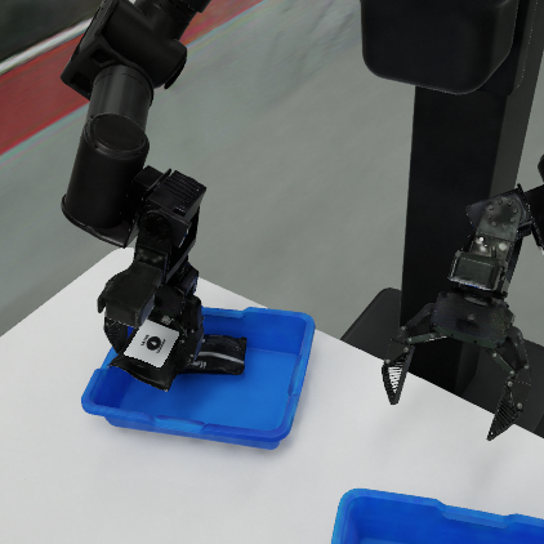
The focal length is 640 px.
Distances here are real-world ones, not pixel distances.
What's the length of the vector from the spot at 25,313 to the spot at 56,482?
=> about 1522 mm
Now find how far the spot at 415,437 is from the spot at 132,151.
=> about 565 mm
Find the distance between the spot at 254,386 and the camera.
=> about 1012 mm
